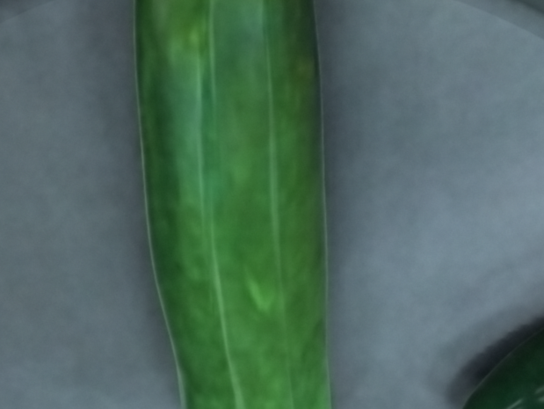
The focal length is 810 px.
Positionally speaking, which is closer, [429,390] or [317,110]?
[317,110]

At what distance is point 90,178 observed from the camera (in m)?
0.220

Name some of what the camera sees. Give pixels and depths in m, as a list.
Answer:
- small green chili pepper (542, 377): 0.220 m

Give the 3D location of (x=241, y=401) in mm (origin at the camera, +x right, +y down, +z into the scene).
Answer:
(-7, 49, 204)

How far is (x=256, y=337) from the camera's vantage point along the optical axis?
0.633ft

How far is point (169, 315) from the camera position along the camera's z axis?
0.196 metres

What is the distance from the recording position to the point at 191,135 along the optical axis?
16.1cm

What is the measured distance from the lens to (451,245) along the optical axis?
8.75 inches

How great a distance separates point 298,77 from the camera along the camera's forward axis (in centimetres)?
16.2

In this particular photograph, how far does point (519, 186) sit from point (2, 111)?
0.134 m

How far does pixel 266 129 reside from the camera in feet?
0.534

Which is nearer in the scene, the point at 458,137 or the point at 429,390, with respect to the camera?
the point at 458,137

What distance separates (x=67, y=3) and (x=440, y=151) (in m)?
0.097

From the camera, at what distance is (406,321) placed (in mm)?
239

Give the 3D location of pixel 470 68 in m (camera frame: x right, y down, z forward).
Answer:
(0.048, -0.033, 0.192)

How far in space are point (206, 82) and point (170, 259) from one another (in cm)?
4.6

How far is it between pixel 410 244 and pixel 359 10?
0.069m
